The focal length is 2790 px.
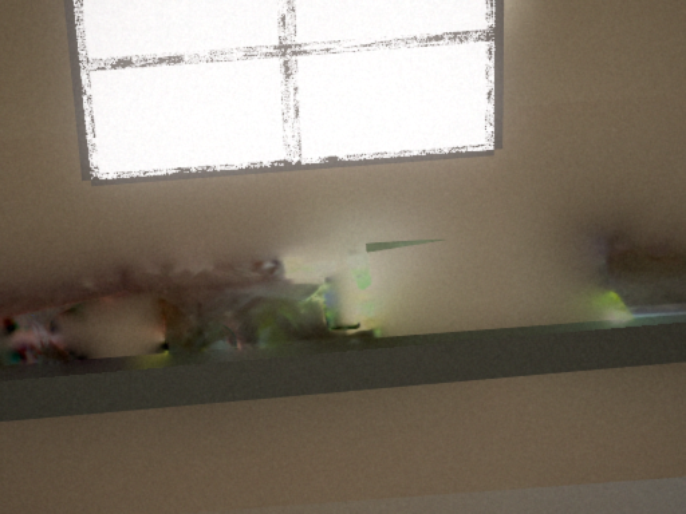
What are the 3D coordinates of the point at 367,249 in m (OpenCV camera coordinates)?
(0.035, -0.010, 3.929)

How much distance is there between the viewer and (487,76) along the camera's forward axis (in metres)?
3.666

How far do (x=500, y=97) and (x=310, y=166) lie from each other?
0.888 feet

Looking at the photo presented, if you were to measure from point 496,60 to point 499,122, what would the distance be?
0.097 m

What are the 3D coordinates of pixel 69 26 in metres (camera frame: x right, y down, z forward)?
(-0.350, -0.295, 3.560)

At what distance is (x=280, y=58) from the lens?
3618 mm

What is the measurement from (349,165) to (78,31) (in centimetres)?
41.7

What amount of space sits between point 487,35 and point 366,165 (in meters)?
0.250

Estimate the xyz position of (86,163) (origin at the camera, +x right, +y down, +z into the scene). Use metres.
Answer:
(-0.340, -0.123, 3.687)

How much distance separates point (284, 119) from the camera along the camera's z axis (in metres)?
3.675

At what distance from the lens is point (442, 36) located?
142.63 inches

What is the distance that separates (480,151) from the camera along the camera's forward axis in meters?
3.736

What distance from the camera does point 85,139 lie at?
3.664 m

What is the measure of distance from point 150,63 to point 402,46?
0.328 m

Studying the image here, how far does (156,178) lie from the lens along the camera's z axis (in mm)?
3711

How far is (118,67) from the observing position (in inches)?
141.86

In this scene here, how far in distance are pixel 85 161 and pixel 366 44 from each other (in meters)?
0.406

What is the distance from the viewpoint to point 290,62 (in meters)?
3.623
